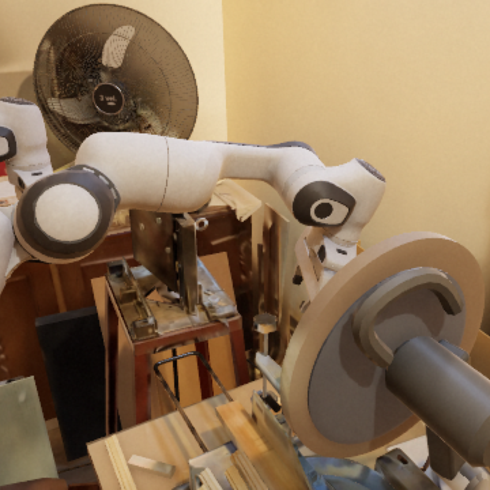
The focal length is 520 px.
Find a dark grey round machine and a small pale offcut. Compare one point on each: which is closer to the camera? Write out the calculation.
Dark grey round machine: pixel (360, 360), depth ≈ 64.0 cm
Small pale offcut: pixel (157, 468), depth ≈ 98.1 cm
Comparison: 64.0 < 98.1
Answer: dark grey round machine
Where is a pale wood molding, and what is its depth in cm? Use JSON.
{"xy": [117, 462], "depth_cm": 99.4}
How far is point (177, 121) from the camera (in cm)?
189.7
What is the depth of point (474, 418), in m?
0.55
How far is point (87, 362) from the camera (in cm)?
193.9
